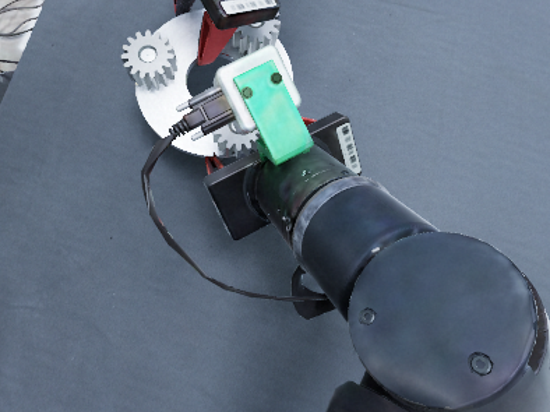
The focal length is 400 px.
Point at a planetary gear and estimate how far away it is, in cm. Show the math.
Pixel: (138, 69)
Endpoints: (138, 32), (160, 83)
Size in pixels = √((160 − 138)² + (83 − 32)²) = 56 px
True size ≈ 4.3 cm
Depth = focal length × true size / size in pixels = 400 × 4.3 / 56 = 30.7 cm
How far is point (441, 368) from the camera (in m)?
0.122
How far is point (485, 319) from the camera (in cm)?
12.3
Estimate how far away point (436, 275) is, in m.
0.141
